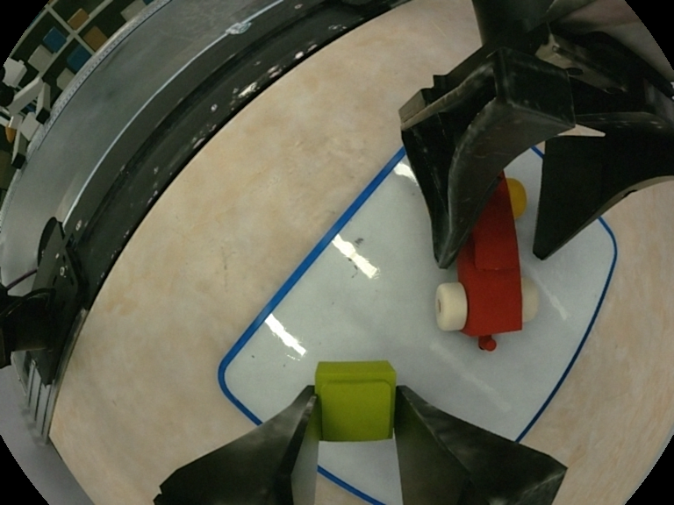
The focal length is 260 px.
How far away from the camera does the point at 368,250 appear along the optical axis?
0.16 m

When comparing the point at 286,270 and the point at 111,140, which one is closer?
the point at 286,270

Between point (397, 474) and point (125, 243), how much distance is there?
0.975 feet

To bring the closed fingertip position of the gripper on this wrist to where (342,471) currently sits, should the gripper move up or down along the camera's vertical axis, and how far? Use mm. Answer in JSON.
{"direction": "down", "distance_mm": 81}

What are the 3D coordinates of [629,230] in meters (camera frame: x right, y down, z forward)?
(0.297, -0.023, 0.147)

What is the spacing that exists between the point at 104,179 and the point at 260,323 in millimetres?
230

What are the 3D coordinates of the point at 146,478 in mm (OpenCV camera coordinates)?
(-197, 233, 147)

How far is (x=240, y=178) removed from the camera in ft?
0.61

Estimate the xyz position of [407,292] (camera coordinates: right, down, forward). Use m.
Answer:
(0.043, 0.025, 0.157)

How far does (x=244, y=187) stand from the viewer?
18.4 cm

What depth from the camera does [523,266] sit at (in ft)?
0.50

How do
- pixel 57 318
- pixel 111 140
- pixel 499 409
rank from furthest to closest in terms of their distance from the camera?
1. pixel 111 140
2. pixel 57 318
3. pixel 499 409

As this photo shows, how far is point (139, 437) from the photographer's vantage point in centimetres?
15.6

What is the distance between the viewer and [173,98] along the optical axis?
199mm

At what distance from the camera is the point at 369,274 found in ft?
0.53

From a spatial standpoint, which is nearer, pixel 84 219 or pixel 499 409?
pixel 499 409

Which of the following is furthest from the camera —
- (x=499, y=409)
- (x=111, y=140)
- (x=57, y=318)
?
(x=111, y=140)

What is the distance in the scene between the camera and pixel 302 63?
7.98 inches

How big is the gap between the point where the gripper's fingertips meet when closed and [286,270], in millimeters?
100

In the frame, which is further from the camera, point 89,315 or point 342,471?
point 89,315

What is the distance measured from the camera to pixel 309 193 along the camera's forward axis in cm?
17.8

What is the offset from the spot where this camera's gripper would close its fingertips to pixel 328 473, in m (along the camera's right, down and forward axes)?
(-0.013, 0.083, 0.038)

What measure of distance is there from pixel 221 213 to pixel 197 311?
75 millimetres

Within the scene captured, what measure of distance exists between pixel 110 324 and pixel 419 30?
430 millimetres

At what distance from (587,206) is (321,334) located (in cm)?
16.9

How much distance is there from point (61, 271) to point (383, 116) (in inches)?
13.76

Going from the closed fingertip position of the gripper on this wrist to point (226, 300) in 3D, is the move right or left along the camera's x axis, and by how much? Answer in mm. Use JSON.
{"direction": "left", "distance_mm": 84}
